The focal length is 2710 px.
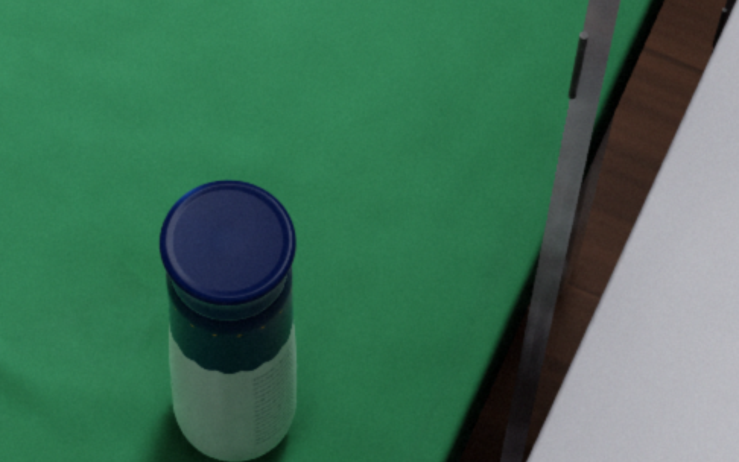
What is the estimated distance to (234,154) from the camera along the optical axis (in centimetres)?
116.0

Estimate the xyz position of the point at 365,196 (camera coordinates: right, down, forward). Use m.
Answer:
(-0.002, -0.015, 1.154)

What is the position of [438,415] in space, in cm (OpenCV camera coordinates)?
(2.8, 7.6, 111.5)

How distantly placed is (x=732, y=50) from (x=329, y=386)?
237 mm

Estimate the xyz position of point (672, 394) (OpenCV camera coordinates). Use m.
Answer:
(0.126, 0.068, 1.121)

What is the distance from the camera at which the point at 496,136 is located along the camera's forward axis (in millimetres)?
1167

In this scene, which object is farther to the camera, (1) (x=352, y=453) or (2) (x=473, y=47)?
(2) (x=473, y=47)

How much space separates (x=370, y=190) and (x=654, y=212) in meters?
0.12

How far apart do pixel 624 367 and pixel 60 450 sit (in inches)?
9.27

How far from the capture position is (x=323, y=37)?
1.19 meters

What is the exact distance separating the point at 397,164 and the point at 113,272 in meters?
0.13

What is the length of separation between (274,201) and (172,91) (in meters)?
0.22

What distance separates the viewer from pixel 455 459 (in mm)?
1148

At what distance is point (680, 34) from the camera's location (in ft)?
6.70

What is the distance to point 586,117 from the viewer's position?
1.02 m

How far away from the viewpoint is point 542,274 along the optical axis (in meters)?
1.16

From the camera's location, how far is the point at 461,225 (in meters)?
1.15

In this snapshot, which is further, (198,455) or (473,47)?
(473,47)

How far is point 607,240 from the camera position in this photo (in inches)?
77.60

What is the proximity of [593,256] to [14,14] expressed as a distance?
850 mm
